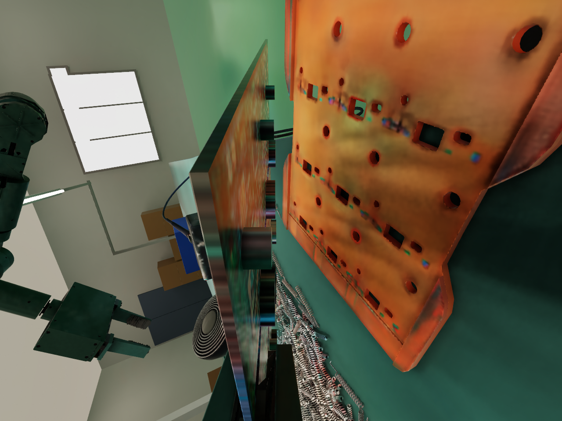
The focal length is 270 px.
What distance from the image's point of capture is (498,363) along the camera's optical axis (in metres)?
0.123

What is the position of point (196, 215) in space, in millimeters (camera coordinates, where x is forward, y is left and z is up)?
(665, 213, -12)

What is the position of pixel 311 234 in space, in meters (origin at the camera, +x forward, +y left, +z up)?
(0.255, -0.029, -0.023)

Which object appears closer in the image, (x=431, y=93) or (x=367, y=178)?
(x=431, y=93)

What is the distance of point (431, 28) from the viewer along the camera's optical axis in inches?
4.24

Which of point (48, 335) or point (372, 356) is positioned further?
point (48, 335)

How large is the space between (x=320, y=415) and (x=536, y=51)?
40.4 centimetres

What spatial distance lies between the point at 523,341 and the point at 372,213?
89mm

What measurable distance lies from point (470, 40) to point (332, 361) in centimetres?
31.0

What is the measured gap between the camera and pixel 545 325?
0.336 ft

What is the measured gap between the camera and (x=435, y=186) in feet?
0.407

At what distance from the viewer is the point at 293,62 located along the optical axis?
204 millimetres

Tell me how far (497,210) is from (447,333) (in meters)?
0.078

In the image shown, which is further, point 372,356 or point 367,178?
point 372,356

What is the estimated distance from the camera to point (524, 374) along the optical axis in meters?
0.114

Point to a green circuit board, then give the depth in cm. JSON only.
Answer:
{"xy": [221, 200], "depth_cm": 2.2}

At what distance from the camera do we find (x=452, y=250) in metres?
0.128

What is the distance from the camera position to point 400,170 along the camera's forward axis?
14.0 cm
